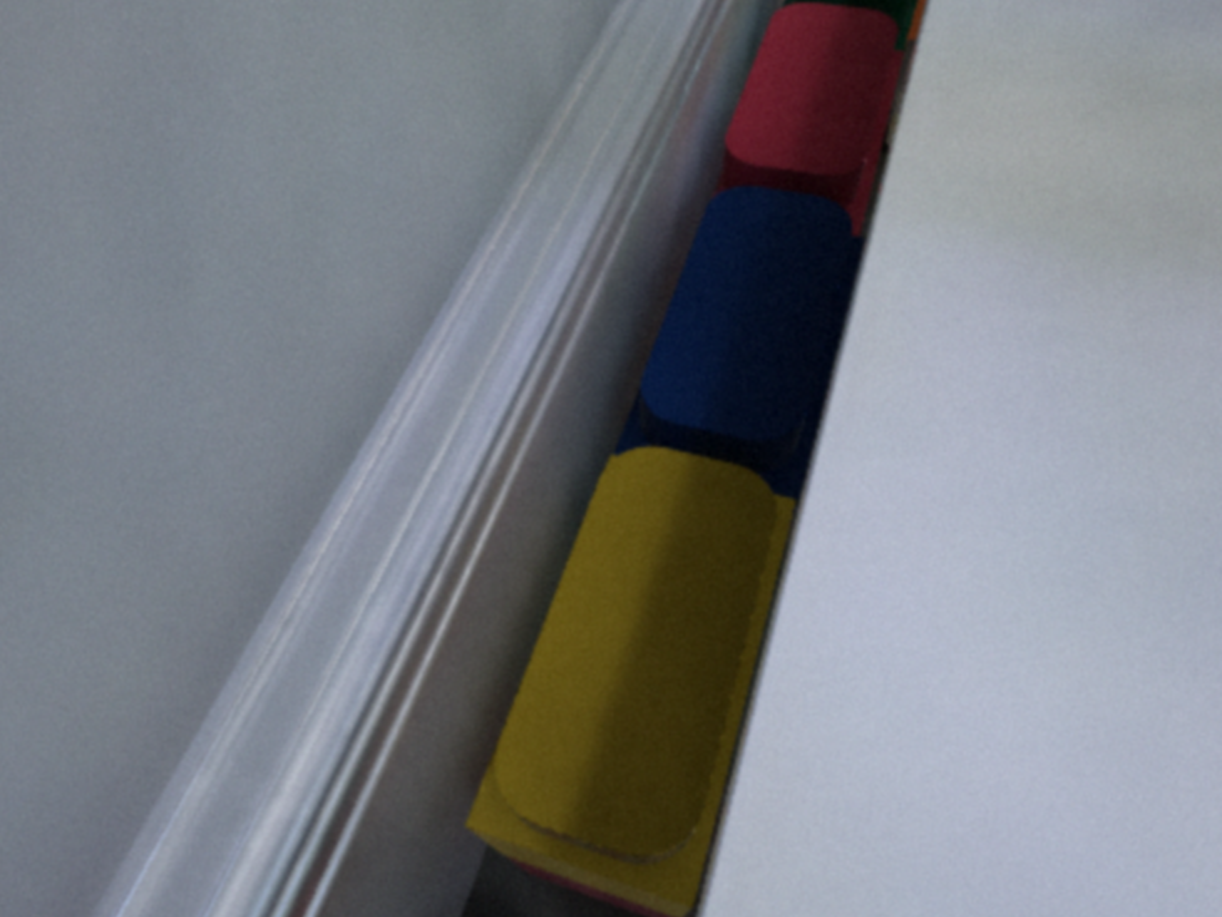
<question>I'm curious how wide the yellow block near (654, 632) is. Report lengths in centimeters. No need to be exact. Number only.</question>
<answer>15</answer>
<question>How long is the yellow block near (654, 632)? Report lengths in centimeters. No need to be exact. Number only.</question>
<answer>30</answer>
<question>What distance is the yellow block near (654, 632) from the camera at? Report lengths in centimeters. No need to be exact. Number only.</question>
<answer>49</answer>
